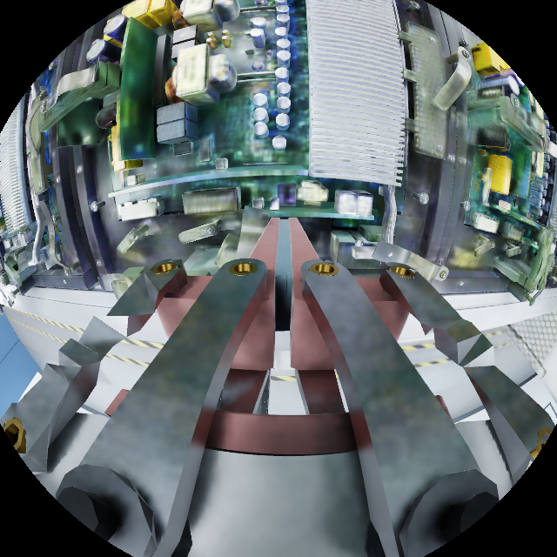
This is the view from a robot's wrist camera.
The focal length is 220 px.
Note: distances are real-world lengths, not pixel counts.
Question: Between the point at column 271, row 438 and the point at column 436, row 187, how far is it? No need to be exact. Don't use digits.
Answer: Seventeen centimetres

Question: Between the point at column 458, row 178 and the point at column 209, row 151, how far is it? No need to be exact. Don't use digits.
Answer: Eighteen centimetres

Question: Between the point at column 208, row 119 and the point at column 431, row 210, how far is it? No need to be exact. Don't use digits.
Answer: Seventeen centimetres

